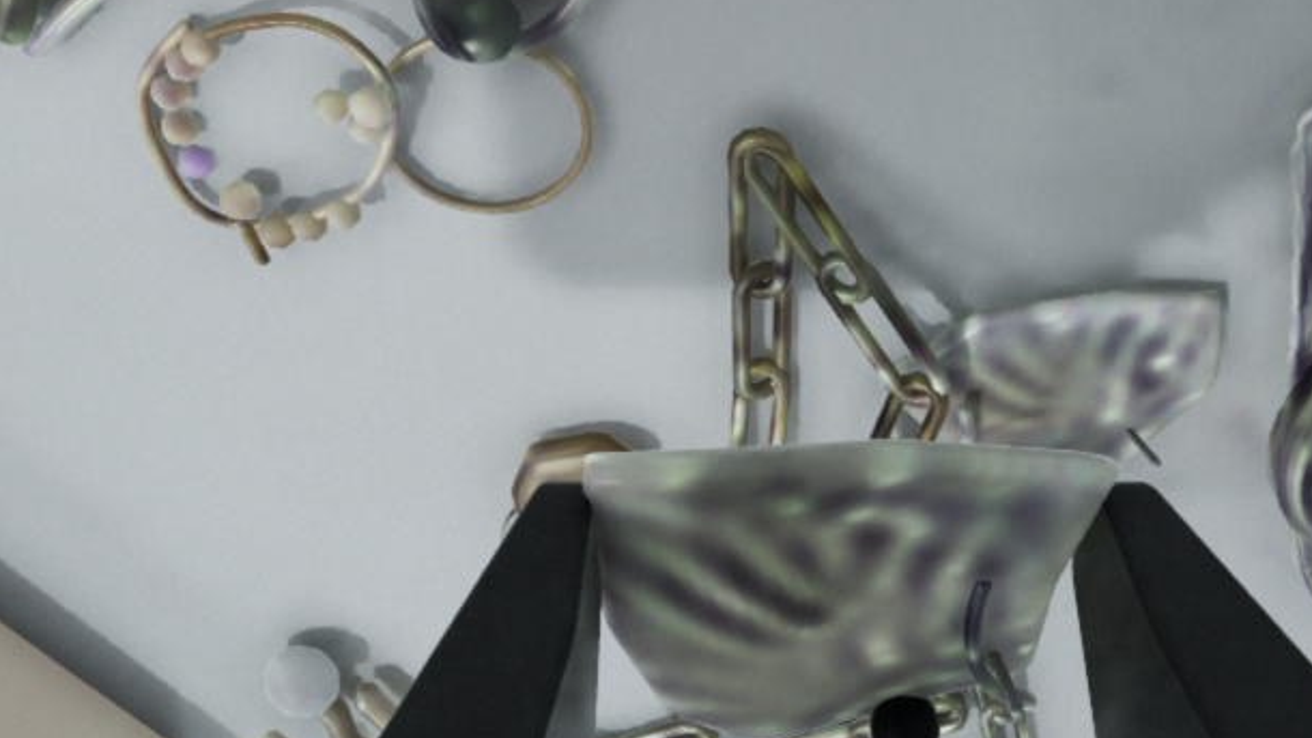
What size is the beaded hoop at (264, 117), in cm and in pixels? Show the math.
Real span ≈ 2.4 cm
Opposite edges: (163, 37), (363, 195)
Span in the image = √((363 - 163)² + (195 - 37)²) = 255 px
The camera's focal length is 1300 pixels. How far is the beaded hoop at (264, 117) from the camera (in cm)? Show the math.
Distance = focal length × real span / span in the image = 1300 × 2.4 / 255 = 12.2 cm
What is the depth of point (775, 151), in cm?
13.3
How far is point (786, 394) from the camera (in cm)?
15.5
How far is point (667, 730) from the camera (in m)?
0.202
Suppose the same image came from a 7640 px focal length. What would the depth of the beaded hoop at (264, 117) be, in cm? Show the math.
Distance = focal length × real span / span in the image = 7640 × 2.4 / 255 = 71.9 cm
